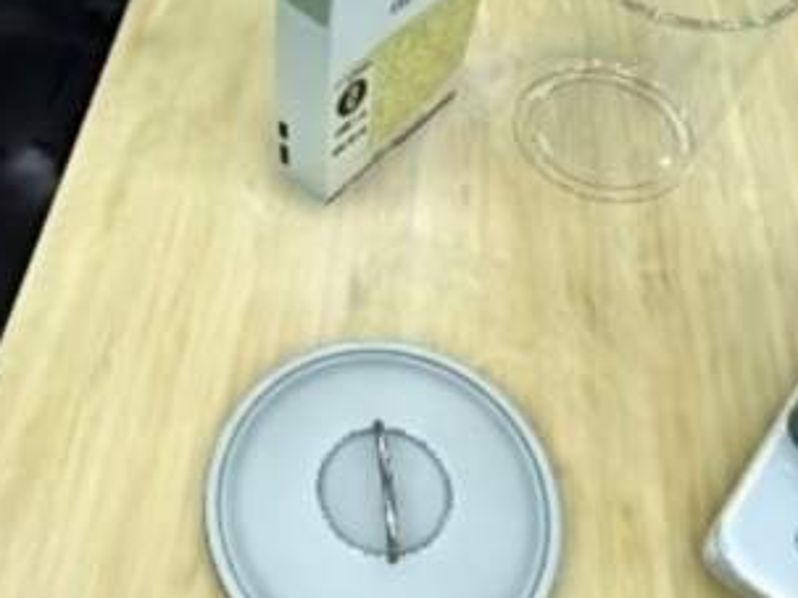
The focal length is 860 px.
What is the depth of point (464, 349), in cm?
33.1
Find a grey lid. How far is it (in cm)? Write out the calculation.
Location: (377, 472)
Edges: (203, 518), (562, 518)
Apparent size = 562 - 203 = 359 px
Actual size ≈ 12.0 cm
Depth = focal length * actual size / apparent size = 860 * 12.0 / 359 = 28.7 cm
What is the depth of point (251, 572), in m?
0.279
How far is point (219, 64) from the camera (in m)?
0.418
